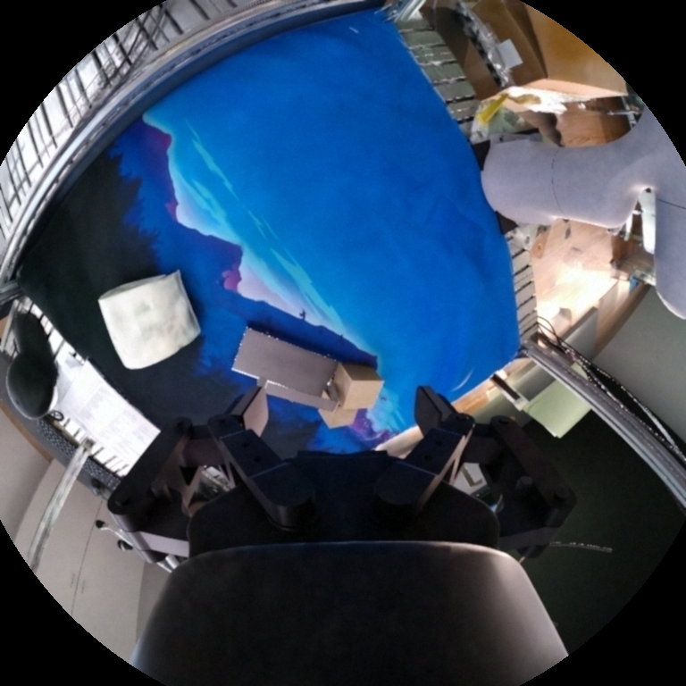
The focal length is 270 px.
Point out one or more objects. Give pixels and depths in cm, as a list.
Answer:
- black keyboard (71,448): 43.3 cm
- paper sheet (73,372): 35.6 cm
- white toilet paper (163,304): 30.4 cm
- metal bracket (305,382): 46.8 cm
- white paper sheets (103,409): 40.6 cm
- light tan cube (362,382): 41.8 cm

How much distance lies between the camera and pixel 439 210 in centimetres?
37.4

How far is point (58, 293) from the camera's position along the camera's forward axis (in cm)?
28.4

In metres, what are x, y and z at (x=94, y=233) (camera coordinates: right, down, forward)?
(-0.408, -0.179, 0.272)

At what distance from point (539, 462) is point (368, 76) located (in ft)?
1.578

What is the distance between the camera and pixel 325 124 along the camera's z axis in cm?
28.9

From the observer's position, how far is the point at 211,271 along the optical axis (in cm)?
35.5

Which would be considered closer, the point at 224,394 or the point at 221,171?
the point at 221,171

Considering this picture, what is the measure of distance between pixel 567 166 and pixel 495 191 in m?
0.149

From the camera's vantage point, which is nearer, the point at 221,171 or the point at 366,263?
the point at 221,171

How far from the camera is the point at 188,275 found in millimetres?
349

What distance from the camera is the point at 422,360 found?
19.87 inches

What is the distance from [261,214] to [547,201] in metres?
0.409

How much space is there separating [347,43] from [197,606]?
526 mm

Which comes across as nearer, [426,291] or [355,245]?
[355,245]

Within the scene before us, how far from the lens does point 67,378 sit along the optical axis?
356 mm

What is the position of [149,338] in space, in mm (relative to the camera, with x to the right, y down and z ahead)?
(-265, -6, 298)

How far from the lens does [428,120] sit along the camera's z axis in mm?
300
